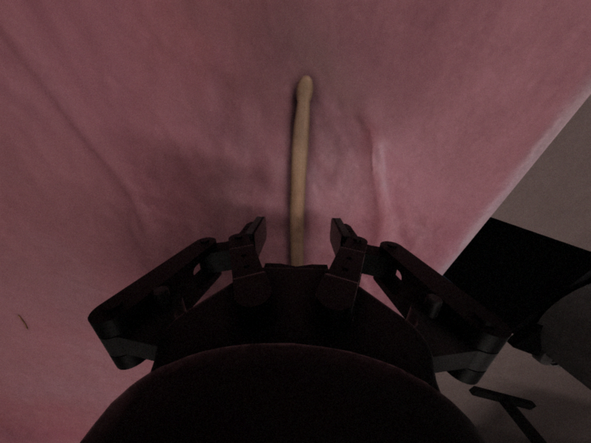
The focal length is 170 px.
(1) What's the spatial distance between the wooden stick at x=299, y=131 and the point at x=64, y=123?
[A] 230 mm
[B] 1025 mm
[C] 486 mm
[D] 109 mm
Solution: [A]
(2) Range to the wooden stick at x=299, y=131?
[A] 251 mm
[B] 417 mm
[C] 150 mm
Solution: [C]
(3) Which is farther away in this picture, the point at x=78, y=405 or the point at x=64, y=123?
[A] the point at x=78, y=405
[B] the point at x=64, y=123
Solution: [A]
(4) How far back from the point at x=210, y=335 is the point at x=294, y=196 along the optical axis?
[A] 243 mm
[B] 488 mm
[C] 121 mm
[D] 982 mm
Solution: [C]
